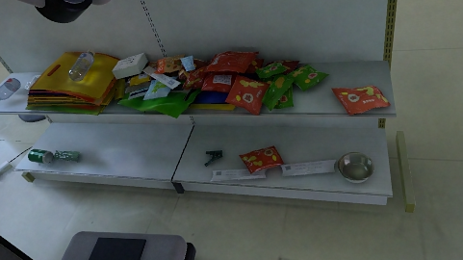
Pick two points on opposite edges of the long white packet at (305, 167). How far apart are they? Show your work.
Actual span ≈ 20.7 cm
Edge pixels: (283, 170), (333, 165)
Span in pixels = sqrt((333 - 283)^2 + (170 - 165)^2) = 50 px
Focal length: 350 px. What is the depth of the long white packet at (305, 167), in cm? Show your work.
Depth = focal length * actual span / span in pixels = 350 * 20.7 / 50 = 144.9 cm
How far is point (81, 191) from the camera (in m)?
1.757
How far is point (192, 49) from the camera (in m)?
1.440
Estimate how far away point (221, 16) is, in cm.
130.3
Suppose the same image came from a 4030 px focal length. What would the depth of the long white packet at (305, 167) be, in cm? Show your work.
Depth = focal length * actual span / span in pixels = 4030 * 20.7 / 50 = 1668.4 cm
